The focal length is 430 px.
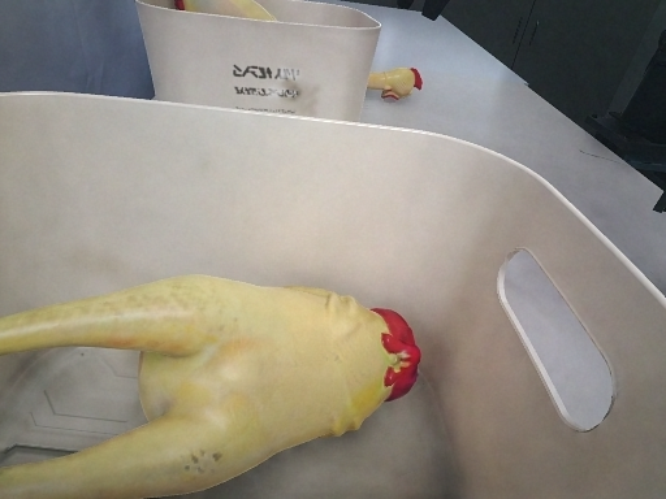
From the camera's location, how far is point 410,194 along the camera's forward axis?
217mm

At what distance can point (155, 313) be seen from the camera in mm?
156

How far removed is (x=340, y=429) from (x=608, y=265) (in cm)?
13.4

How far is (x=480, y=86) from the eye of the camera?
0.92m

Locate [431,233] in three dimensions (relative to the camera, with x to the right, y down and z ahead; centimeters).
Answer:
(5.1, -0.8, 22.2)

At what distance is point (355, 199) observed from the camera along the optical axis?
0.22 meters

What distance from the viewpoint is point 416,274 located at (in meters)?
0.24

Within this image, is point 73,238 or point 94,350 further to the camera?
point 94,350

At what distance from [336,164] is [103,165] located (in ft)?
0.36

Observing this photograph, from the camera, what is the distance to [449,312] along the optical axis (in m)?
0.23

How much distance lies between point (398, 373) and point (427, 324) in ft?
0.13

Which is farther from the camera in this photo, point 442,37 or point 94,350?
point 442,37

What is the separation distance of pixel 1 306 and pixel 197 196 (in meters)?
0.10

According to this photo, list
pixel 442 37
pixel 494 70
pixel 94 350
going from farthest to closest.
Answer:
pixel 442 37
pixel 494 70
pixel 94 350

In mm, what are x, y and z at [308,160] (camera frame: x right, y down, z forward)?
(-12, -43, 208)

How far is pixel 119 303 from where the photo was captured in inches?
6.02

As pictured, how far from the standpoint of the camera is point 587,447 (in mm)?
130
